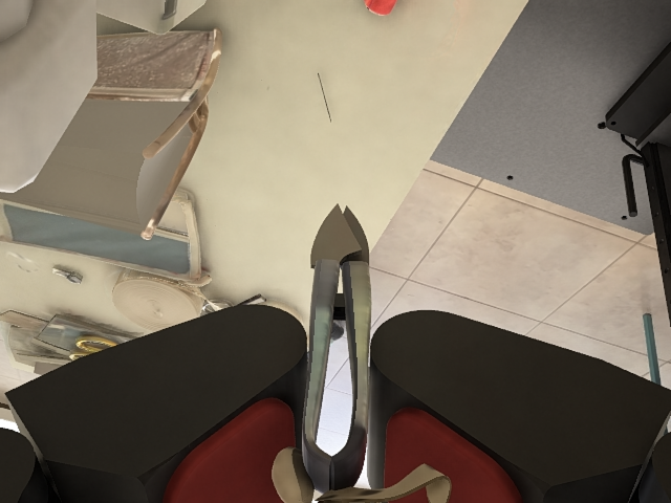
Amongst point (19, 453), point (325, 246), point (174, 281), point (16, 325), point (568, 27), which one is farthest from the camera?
point (16, 325)

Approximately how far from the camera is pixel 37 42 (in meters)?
0.21

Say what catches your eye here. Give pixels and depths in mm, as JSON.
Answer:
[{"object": "thread clippers", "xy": [329, 476], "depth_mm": 101}]

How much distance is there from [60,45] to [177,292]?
46.3 cm

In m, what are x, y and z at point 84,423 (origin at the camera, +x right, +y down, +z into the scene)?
(-0.044, 0.030, 0.111)

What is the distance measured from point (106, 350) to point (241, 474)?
3.7 centimetres

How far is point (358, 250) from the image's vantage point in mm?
162

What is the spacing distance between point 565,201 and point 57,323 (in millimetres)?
752

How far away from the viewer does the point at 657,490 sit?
0.10 metres

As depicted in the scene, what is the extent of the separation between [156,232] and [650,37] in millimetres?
608

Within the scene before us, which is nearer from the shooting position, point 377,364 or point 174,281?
point 377,364

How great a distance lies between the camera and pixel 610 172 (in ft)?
3.04

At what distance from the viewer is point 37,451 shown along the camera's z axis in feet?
0.36

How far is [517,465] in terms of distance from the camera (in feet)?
0.34

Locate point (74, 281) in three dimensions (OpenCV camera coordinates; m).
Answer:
(-0.292, 0.033, 0.711)

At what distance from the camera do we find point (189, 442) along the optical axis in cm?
10.7

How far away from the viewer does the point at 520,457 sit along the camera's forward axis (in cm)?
10.4

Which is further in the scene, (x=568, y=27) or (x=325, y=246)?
(x=568, y=27)
